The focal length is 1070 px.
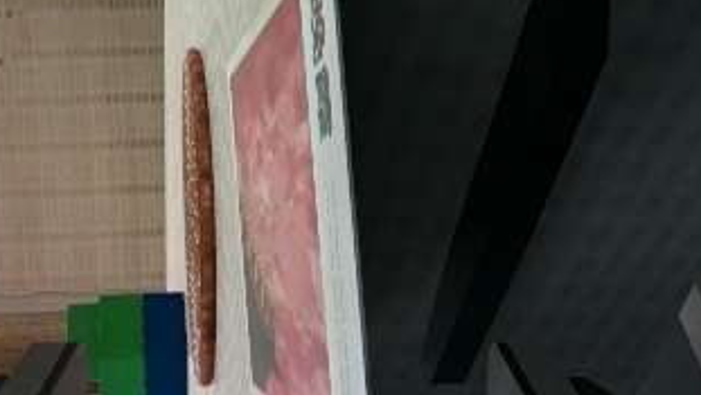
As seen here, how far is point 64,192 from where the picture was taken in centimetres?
155.9

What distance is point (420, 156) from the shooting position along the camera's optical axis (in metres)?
0.216

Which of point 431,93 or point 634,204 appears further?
point 634,204

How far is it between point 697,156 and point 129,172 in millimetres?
1396

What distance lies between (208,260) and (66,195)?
3.892 feet

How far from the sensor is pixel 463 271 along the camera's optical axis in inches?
9.40

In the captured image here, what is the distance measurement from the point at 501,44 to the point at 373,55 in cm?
2.3

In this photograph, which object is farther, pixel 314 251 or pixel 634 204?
pixel 634 204

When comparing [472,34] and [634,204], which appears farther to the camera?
[634,204]

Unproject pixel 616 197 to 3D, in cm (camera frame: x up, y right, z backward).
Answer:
(0.0, 5.8, -24.0)

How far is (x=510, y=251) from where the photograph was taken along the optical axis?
0.228 meters

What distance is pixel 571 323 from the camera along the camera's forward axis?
0.911 ft

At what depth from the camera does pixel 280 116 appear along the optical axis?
0.697 feet

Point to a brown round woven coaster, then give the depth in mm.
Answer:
[199, 111], 442 mm

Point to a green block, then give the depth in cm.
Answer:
[120,355], 75.0 cm

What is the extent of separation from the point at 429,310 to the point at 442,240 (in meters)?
0.027

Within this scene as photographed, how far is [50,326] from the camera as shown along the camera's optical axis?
65.62 inches

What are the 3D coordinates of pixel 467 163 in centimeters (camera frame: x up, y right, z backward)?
(0.7, 2.4, -22.0)

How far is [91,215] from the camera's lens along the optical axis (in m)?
1.577
